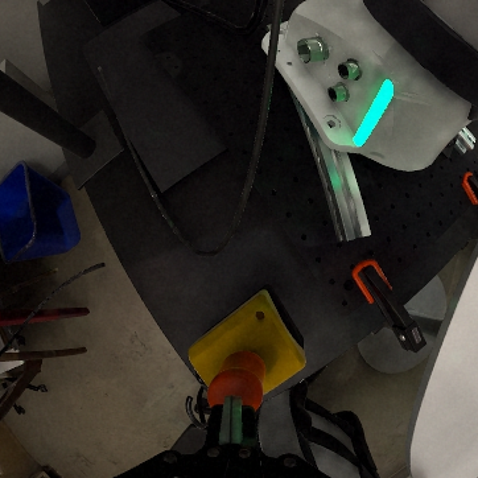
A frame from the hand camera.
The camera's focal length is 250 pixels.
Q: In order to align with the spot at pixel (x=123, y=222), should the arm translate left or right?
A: left
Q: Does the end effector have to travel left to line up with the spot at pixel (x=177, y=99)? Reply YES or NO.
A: YES
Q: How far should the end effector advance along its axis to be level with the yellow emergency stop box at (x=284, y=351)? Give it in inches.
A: approx. 2.0 in
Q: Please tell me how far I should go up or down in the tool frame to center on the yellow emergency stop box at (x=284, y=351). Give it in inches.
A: up: 0.2 in
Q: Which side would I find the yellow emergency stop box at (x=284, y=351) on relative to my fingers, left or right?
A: right
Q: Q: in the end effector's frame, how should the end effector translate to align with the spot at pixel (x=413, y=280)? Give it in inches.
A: right: 7.7 in; up: 1.5 in
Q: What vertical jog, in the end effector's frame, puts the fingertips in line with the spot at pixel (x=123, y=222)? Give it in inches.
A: up: 3.9 in
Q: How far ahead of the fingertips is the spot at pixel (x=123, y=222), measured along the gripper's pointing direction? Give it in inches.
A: approx. 5.3 in
